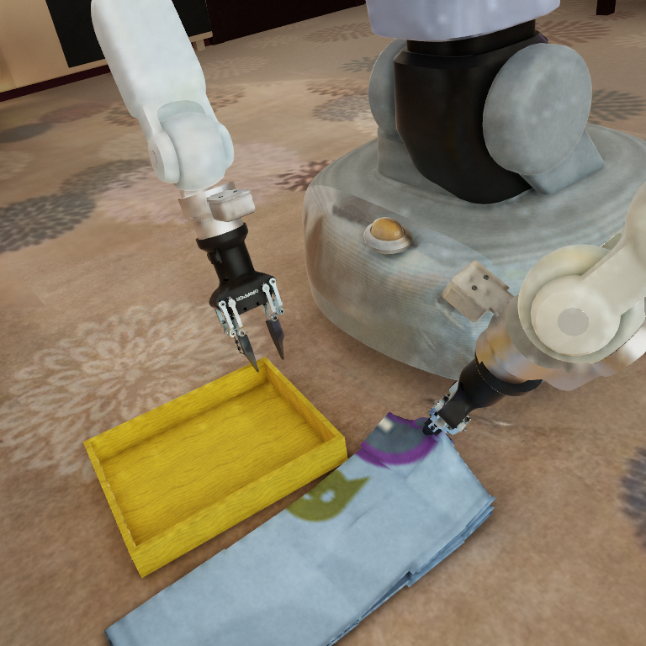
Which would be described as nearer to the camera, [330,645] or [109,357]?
[330,645]

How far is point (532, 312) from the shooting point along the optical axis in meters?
0.489

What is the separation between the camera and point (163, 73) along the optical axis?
2.479ft

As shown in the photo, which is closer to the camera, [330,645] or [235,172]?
[330,645]

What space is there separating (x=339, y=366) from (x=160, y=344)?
0.340m

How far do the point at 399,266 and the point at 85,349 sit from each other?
63.5 centimetres

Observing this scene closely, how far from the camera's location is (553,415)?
0.837 metres

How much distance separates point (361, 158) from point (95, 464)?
623 mm

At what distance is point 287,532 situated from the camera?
726 mm

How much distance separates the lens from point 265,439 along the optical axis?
865 millimetres

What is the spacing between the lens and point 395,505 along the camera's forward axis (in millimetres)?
725

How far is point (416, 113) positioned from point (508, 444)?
17.22 inches

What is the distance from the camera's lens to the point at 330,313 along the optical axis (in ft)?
3.238

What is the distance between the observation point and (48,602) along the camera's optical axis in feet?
2.302

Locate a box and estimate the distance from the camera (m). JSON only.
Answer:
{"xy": [149, 459], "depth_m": 0.863}

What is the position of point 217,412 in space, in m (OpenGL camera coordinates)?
(-0.158, -0.134, -0.925)

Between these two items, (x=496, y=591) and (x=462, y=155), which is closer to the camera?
(x=496, y=591)

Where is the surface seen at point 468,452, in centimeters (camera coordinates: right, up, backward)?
(18.8, -16.8, -80.2)
